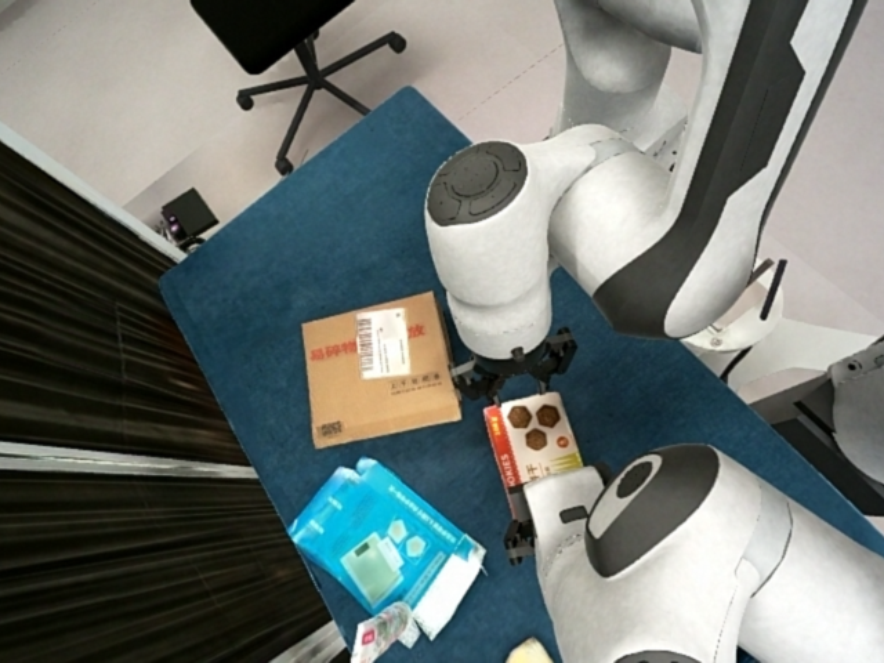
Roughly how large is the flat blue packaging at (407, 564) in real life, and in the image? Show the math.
Physical span ≈ 23.9 cm
Edge pixels: (319, 490), (457, 605)
Apparent span = sqrt((457 - 319)^2 + (605 - 490)^2) = 180 px
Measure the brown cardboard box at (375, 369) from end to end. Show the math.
Physical span ≈ 20.7 cm
Edge pixels: (308, 383), (453, 354)
Apparent span = sqrt((453 - 308)^2 + (383 - 354)^2) = 148 px
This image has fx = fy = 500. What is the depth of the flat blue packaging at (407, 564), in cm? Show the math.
Depth = focal length * physical span / apparent span = 500 * 23.9 / 180 = 66.4 cm
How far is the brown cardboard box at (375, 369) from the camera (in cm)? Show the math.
Depth = focal length * physical span / apparent span = 500 * 20.7 / 148 = 69.9 cm
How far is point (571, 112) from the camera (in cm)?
62.4
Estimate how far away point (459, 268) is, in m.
0.351
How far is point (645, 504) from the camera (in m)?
0.304
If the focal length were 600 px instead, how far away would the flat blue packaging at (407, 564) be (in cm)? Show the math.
Depth = focal length * physical span / apparent span = 600 * 23.9 / 180 = 79.7 cm
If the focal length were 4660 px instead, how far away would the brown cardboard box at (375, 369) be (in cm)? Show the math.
Depth = focal length * physical span / apparent span = 4660 * 20.7 / 148 = 651.8 cm
